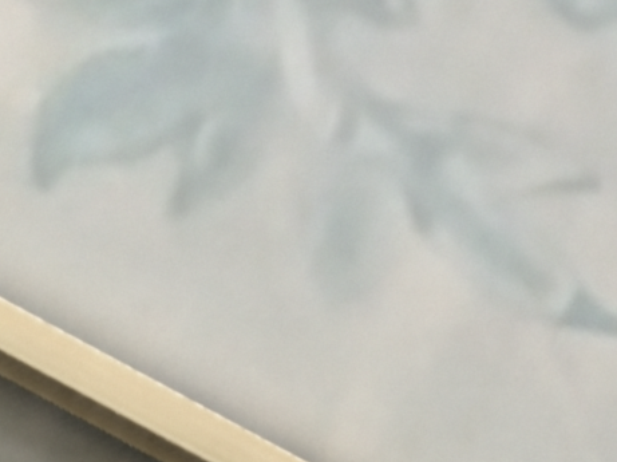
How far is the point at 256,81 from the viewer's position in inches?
7.65

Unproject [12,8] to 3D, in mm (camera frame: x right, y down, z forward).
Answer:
(-44, -33, 197)

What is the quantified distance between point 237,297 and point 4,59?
4.9 centimetres

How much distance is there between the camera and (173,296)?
189 mm

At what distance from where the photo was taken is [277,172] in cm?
19.2

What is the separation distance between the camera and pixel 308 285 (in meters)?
0.188

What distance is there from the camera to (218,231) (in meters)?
0.190

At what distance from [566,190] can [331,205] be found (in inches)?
1.38

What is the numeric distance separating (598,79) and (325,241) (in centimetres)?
4.8

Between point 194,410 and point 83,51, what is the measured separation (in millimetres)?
61

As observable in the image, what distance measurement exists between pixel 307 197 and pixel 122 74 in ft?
0.108

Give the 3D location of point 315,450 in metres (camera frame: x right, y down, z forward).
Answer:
(0.001, 0.031, 0.184)

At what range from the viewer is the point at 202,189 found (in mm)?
191

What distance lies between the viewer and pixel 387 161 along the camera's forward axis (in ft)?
0.628

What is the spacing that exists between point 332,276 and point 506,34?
4.5cm

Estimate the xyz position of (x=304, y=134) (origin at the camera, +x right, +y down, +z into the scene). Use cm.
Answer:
(-0.1, -1.4, 19.3)

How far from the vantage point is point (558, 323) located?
0.187 m

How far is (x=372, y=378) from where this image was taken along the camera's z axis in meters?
0.186
